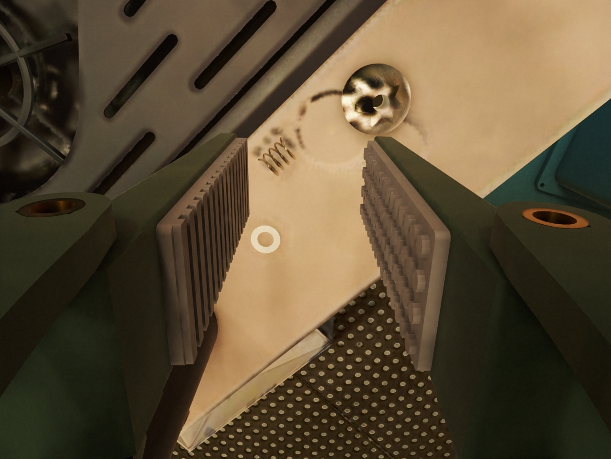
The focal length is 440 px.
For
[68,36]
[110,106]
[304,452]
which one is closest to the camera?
[68,36]

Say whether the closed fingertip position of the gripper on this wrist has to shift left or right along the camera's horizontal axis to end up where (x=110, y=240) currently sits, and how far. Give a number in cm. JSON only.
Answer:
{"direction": "left", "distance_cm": 2.0}

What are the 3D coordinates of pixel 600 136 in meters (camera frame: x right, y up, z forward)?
(0.398, 0.126, 0.589)

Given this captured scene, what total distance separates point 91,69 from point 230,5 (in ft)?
0.202

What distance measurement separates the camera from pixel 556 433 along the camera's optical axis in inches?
1.85

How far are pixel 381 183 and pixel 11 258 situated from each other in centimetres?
6.8

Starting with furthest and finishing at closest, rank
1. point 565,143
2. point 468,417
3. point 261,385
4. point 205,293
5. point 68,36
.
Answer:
1. point 261,385
2. point 565,143
3. point 68,36
4. point 205,293
5. point 468,417

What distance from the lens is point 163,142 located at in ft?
0.601

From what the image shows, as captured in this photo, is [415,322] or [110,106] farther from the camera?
[110,106]

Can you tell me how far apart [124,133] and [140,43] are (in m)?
0.036

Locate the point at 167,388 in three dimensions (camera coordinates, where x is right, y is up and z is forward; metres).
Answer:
(-0.048, -0.055, 0.152)

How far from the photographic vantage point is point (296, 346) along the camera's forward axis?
0.964m

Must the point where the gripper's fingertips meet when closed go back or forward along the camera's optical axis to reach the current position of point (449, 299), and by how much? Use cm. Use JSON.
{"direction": "back", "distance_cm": 6.4}

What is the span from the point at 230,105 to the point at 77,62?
7.8cm

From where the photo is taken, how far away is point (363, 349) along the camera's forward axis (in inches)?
46.46

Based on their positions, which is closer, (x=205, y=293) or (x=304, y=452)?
(x=205, y=293)

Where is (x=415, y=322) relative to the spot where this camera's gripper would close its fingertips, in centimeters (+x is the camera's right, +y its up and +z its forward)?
(1.5, -2.7, -5.8)

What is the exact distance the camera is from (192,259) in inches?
2.43

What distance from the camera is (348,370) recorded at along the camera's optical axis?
1.206m

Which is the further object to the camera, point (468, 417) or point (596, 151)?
point (596, 151)

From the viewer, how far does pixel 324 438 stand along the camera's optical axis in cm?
129.2

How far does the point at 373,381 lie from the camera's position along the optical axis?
1215mm

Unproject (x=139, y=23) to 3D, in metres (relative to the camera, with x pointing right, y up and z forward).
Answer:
(-0.064, 0.079, 0.168)

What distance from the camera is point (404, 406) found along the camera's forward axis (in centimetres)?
124.1

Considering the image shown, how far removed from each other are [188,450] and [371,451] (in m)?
0.592

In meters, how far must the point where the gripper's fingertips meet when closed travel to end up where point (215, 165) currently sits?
0.038

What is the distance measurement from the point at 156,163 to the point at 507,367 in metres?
0.171
